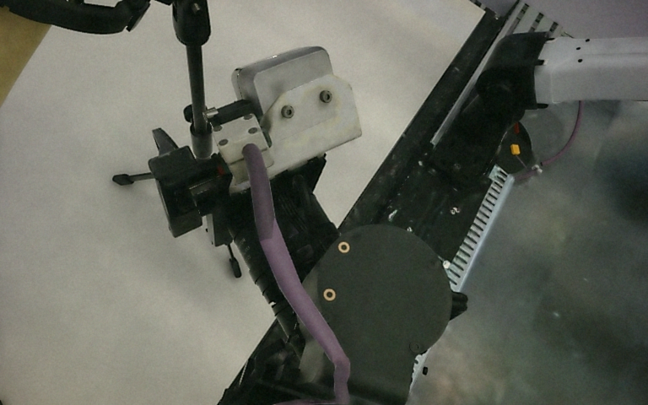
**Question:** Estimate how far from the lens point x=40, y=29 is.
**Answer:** From the look of it, point x=40, y=29 is 20.0 centimetres from the camera.

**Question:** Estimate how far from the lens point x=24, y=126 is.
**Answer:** Point x=24, y=126 sits 51.5 centimetres from the camera.

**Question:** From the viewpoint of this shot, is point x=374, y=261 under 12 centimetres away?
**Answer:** no

